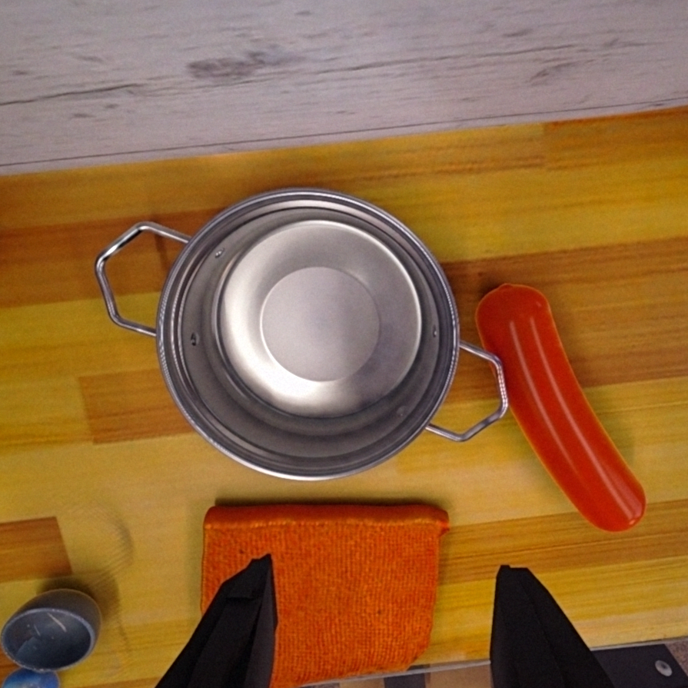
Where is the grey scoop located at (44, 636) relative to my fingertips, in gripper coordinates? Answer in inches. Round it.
Move 6 inches left, 4 inches down and 2 inches forward.
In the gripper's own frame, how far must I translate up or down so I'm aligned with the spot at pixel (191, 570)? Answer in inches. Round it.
In the tool frame, the vertical correction needed to align with the spot at pixel (191, 570) is 3 inches down.
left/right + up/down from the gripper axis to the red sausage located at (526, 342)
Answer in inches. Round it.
Move 2 inches right and 2 inches up.
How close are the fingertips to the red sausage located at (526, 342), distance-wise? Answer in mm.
approx 89 millimeters
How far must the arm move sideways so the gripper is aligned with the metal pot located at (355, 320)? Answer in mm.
Roughly 12 millimeters left.
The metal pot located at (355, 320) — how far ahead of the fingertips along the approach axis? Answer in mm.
84 millimeters ahead.
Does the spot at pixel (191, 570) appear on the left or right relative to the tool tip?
For the spot at pixel (191, 570), it's left.
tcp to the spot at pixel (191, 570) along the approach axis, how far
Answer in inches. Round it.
It's 3 inches.
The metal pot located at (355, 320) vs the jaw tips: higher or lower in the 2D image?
The metal pot located at (355, 320) is higher in the 2D image.
